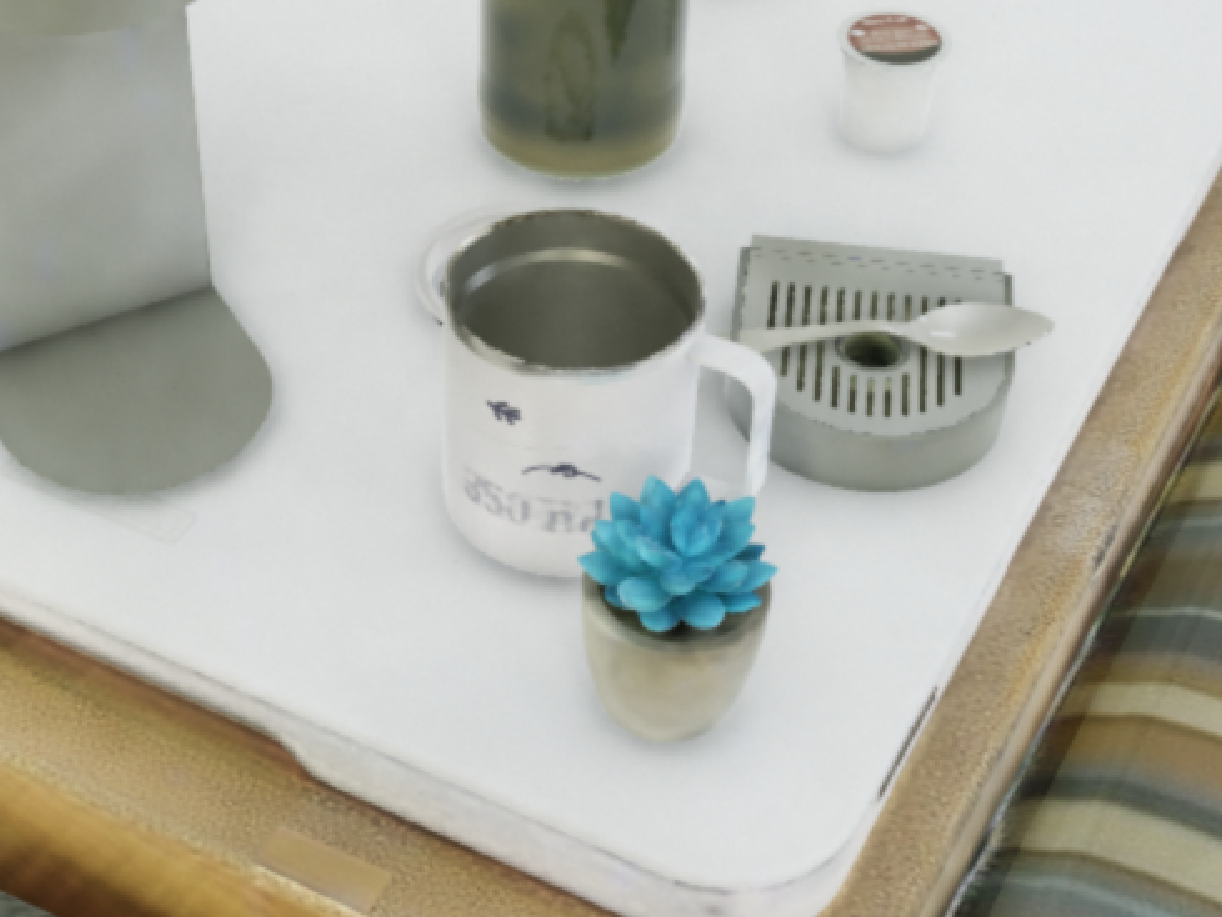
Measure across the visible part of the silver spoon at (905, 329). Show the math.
True span ≈ 10.3 cm
Edges: (775, 329), (1051, 329)
Span in pixels = 1051 − 775 = 276 px
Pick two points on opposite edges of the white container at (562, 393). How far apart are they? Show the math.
True span ≈ 11.3 cm
Edges: (442, 393), (774, 393)
Span in pixels = 774 − 442 = 332 px
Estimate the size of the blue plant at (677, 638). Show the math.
True span ≈ 8.1 cm
Edges: (677, 492), (677, 741)
Span in pixels = 741 − 492 = 249 px
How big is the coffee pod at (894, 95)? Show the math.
True span ≈ 6.1 cm
Edges: (894, 10), (894, 151)
Span in pixels = 151 − 10 = 141 px
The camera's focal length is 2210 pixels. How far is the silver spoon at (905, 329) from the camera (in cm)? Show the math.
Distance from the camera = focal length × true span / span in pixels = 2210 × 10.3 / 276 = 82.5 cm
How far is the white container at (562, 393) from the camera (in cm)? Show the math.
Distance from the camera = focal length × true span / span in pixels = 2210 × 11.3 / 332 = 75.2 cm
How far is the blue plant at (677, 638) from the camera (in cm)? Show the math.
Distance from the camera = focal length × true span / span in pixels = 2210 × 8.1 / 249 = 71.9 cm
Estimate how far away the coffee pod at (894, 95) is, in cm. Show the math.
Distance from the camera = focal length × true span / span in pixels = 2210 × 6.1 / 141 = 95.6 cm
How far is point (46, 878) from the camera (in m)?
0.818
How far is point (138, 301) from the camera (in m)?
0.878
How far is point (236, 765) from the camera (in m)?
0.768
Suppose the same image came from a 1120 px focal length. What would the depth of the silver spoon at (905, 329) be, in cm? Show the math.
Distance from the camera = focal length × true span / span in pixels = 1120 × 10.3 / 276 = 41.8 cm
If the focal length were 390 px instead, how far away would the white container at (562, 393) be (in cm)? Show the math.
Distance from the camera = focal length × true span / span in pixels = 390 × 11.3 / 332 = 13.3 cm
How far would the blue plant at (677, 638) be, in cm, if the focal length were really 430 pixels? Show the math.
Distance from the camera = focal length × true span / span in pixels = 430 × 8.1 / 249 = 14.0 cm
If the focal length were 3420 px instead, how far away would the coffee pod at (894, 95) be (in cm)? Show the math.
Distance from the camera = focal length × true span / span in pixels = 3420 × 6.1 / 141 = 148.0 cm
